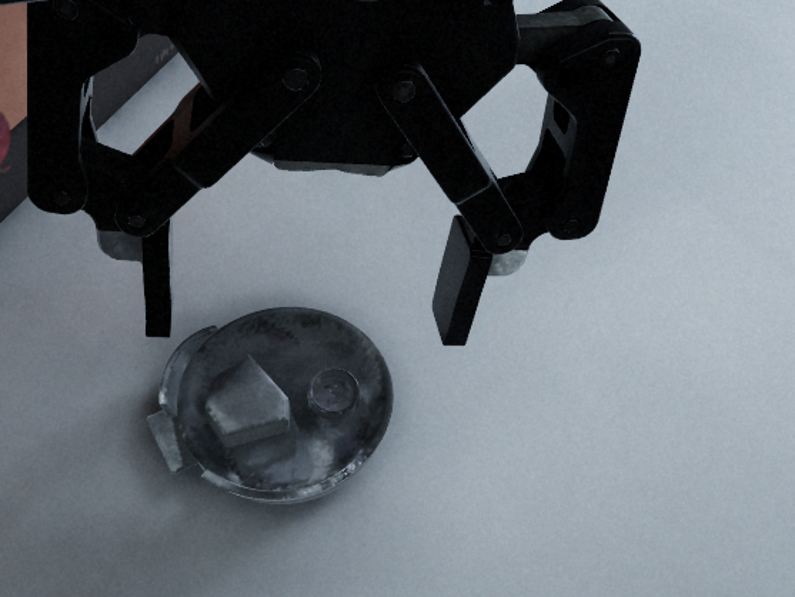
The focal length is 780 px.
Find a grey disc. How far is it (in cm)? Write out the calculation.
Pixel: (267, 369)
Opposite edges: (165, 364), (382, 438)
Span in the image = √((382 − 165)² + (438 − 364)²) = 229 px
Actual span ≈ 8.7 cm
Distance = focal length × actual span / span in the image = 780 × 8.7 / 229 = 29.6 cm
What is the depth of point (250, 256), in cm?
35.2
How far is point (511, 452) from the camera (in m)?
0.307
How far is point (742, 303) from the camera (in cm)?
35.0
